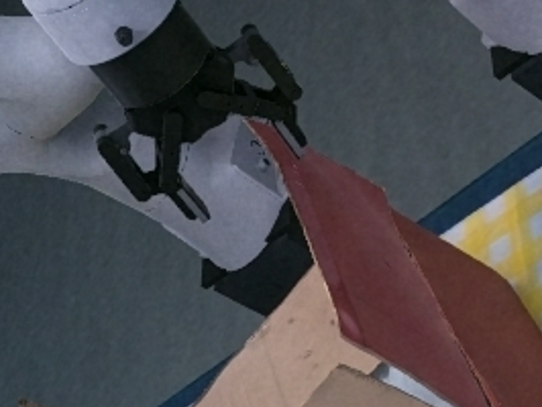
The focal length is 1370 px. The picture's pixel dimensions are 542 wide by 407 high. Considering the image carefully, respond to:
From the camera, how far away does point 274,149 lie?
1085mm

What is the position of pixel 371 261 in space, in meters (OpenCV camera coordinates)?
(0.075, 0.043, 1.020)

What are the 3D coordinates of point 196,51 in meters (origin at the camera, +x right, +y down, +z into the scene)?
(-0.049, -0.100, 0.906)

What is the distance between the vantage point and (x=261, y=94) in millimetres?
973

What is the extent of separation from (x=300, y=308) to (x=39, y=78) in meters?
0.432

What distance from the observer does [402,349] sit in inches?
36.78

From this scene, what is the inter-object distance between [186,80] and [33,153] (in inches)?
27.78

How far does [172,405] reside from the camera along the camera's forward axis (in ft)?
5.528

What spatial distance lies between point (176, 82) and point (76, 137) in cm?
72.3

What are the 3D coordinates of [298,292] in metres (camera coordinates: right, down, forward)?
(0.025, 0.080, 1.248)

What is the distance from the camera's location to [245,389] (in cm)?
124.8

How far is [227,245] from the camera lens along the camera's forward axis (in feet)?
5.498

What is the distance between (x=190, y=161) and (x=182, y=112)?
0.687 m

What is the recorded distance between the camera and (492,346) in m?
1.098

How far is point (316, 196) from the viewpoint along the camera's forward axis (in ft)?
3.446

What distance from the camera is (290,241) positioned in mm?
1657
